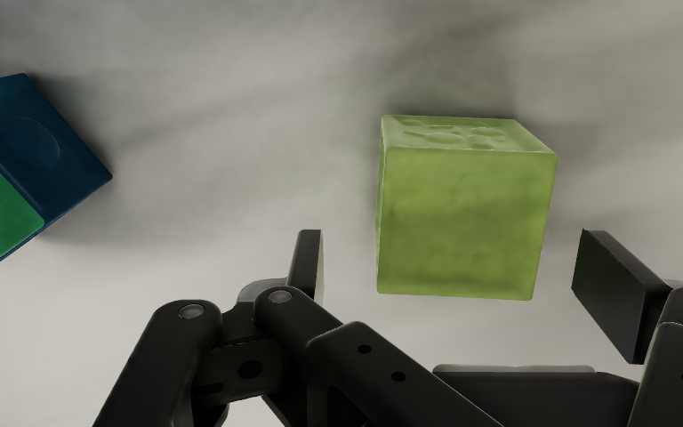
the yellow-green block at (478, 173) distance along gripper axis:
0.6 centimetres
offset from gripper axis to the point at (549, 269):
right 6.1 centimetres and down 4.1 centimetres
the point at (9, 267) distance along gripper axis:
6.7 centimetres
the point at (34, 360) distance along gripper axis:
6.7 centimetres
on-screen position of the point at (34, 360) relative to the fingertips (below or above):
below
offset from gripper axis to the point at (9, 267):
left 19.1 centimetres and down 4.6 centimetres
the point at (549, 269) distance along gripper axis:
5.7 centimetres
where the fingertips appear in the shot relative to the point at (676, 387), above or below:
above
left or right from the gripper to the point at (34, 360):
left
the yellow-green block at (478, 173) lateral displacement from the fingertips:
right 1.1 centimetres
